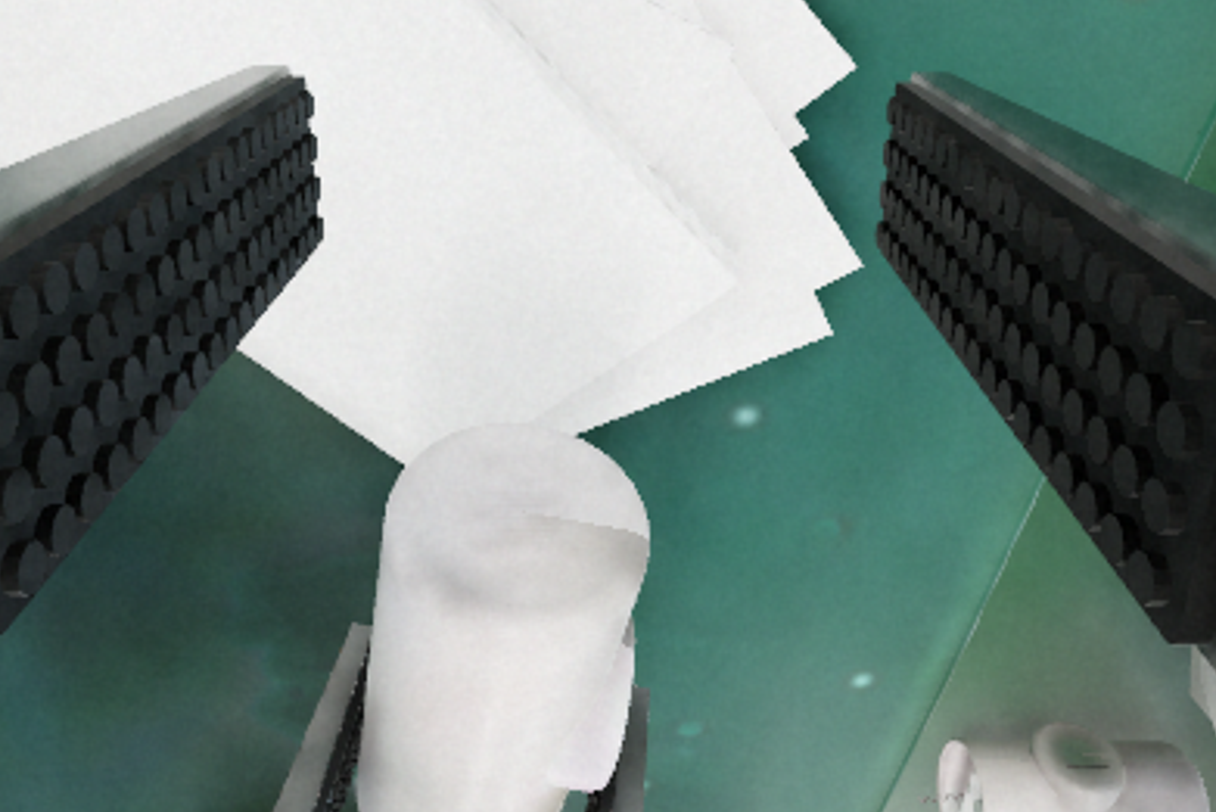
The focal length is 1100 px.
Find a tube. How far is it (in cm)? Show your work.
Position in the image: (483, 748)
Opposite edges: (370, 641), (633, 670)
Size in the image = sqrt((633 - 370)**2 + (670 - 641)**2) = 265 px
True size ~ 4.8 cm
Distance from the camera = focal length * true size / size in the image = 1100 * 4.8 / 265 = 19.9 cm
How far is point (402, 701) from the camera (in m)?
0.189
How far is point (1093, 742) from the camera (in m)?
0.432
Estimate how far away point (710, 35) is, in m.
0.223
